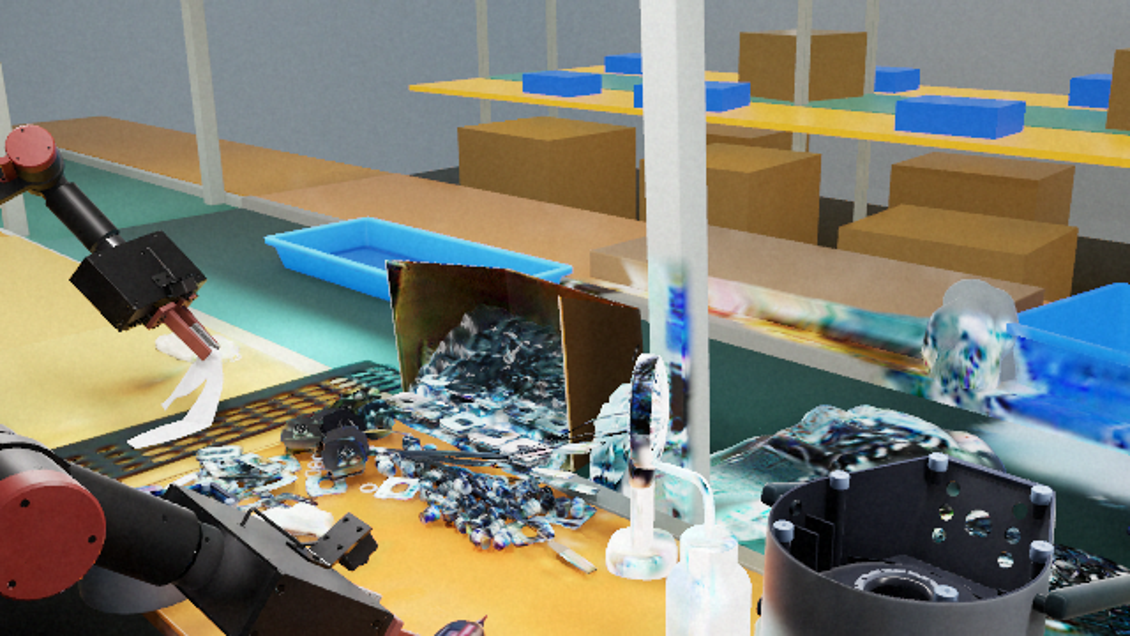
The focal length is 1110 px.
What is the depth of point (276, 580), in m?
0.583
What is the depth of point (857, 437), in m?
1.236
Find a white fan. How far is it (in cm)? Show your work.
Pixel: (629, 552)
Edges: (640, 355), (640, 579)
Span in the image = 579 − 355 = 224 px
Real span ≈ 20.7 cm
Distance = focal length × real span / span in the image = 1110 × 20.7 / 224 = 102.6 cm
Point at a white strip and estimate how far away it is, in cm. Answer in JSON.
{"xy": [209, 373], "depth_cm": 137.2}
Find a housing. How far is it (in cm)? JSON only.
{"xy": [846, 550], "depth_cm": 54.1}
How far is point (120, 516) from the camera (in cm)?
56.8
